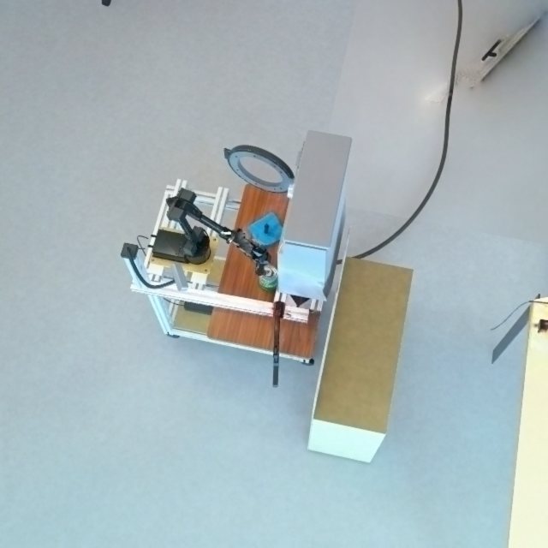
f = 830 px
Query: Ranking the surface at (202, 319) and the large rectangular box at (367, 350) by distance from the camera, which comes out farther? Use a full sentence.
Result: From the camera's viewpoint, the farther of the surface at (202, 319) and the large rectangular box at (367, 350) is the surface at (202, 319).
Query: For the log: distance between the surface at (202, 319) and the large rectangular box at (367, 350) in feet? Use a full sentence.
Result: As the crow flies, the surface at (202, 319) to the large rectangular box at (367, 350) is 2.7 ft.
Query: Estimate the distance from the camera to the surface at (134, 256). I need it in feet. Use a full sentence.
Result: From the viewpoint of this photo, the surface at (134, 256) is 8.5 ft away.
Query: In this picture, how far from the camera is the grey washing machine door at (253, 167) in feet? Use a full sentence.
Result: The grey washing machine door at (253, 167) appears at a camera distance of 9.3 ft.
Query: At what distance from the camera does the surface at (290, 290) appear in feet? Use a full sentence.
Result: The surface at (290, 290) has a depth from the camera of 9.2 ft.
